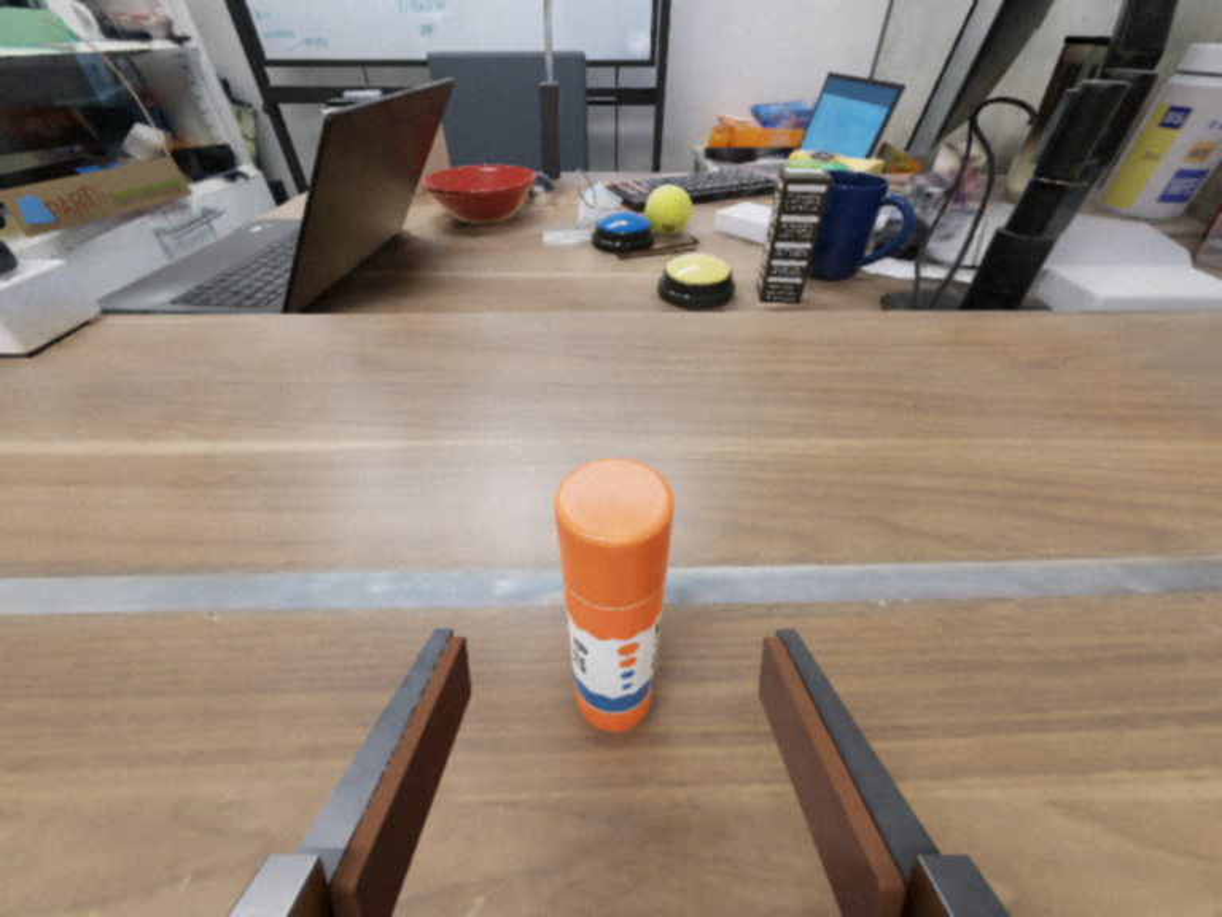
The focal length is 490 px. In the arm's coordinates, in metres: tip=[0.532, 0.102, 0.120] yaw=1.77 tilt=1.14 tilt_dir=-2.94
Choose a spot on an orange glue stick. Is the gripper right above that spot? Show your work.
Orange glue stick: at (618, 647)
Where the gripper would land: (614, 782)
Offset right in the picture ≈ 0.001 m
Offset up in the picture ≈ 0.015 m
Picture right, in the arm's axes = (cos(yaw), sin(yaw)) = (cos(1.77), sin(1.77)) = (-0.198, 0.980)
Picture up, in the arm's axes = (-sin(yaw), cos(yaw)) = (-0.980, -0.198)
Move = offset right · picture right + offset up · picture up = 0.001 · (-0.198, 0.980) + 0.015 · (-0.980, -0.198) = (-0.015, -0.002) m
Target = tip + move = (0.532, 0.102) + (-0.015, -0.002) = (0.517, 0.100) m
Length of the move = √((-0.015)² + (-0.002)²) = 0.015 m
Lined up (within 0.02 m)? 0.015 < 0.02, so yes
